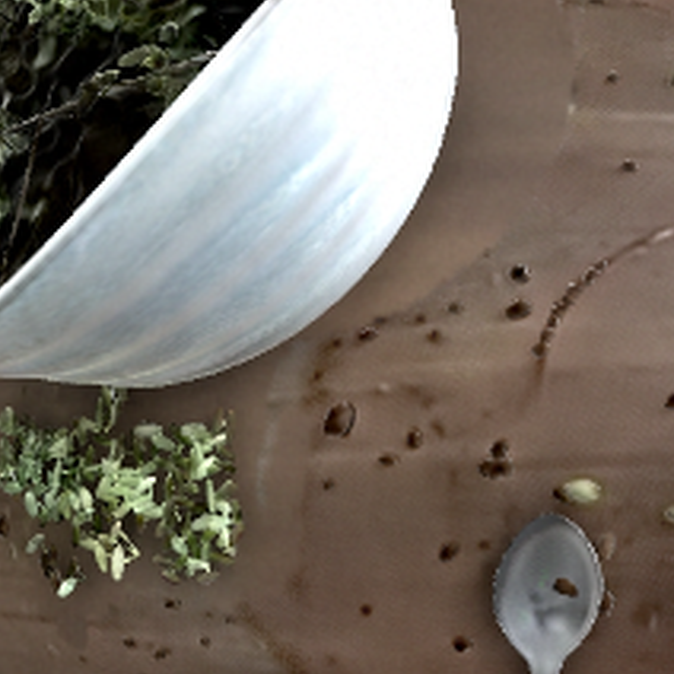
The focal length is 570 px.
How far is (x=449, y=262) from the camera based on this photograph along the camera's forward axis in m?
0.157

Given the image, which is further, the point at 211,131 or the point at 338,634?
the point at 338,634

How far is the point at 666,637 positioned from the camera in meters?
0.124

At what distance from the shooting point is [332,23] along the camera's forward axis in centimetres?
7.9

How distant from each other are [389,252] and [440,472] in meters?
0.063

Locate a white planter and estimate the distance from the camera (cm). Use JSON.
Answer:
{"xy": [128, 87], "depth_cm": 11.9}

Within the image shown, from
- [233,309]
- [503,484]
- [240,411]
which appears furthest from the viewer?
[240,411]

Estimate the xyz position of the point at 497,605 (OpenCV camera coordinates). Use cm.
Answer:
(4.1, 7.0, 13.5)

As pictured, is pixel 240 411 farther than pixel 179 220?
Yes

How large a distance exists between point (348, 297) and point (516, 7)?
109 millimetres

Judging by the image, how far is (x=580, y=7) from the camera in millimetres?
157

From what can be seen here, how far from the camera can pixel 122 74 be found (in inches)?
4.87

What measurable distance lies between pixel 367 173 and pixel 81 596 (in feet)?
0.563

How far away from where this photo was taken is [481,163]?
0.158 m

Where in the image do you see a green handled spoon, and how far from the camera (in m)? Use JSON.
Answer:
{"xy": [564, 624], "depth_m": 0.131}

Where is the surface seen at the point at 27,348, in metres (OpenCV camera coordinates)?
(-0.056, -0.001, 0.094)

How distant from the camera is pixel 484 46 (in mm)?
164

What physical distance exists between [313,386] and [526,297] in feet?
0.210

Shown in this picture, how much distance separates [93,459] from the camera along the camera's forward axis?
18.6 cm
